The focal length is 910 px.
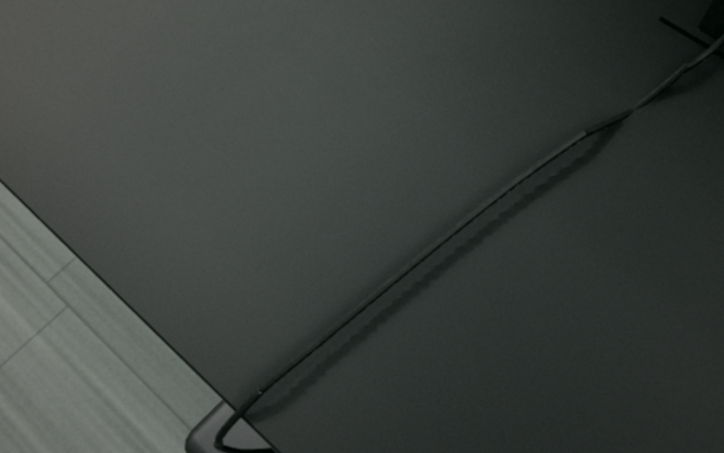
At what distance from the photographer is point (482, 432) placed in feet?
1.507

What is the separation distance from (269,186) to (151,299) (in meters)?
0.095

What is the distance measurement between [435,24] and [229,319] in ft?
0.760

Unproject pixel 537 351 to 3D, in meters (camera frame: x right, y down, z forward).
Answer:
(0.093, 0.066, 0.476)

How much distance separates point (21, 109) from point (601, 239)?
36.9cm

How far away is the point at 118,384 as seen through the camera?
1.287 metres

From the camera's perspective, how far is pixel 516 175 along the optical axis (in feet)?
1.729

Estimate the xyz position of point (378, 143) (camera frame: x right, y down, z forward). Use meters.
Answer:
(0.010, -0.050, 0.547)

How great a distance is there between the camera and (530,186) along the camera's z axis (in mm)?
523

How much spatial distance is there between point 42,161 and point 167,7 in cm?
13.4

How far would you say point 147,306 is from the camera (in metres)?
0.512

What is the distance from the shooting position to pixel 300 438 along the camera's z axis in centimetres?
46.8

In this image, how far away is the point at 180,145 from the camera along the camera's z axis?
1.838 feet

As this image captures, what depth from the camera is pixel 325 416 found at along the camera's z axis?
47.2cm

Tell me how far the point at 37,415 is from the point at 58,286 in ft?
0.647

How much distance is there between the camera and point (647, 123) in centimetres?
53.4

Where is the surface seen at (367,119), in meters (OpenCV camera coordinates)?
(0.003, -0.065, 0.555)
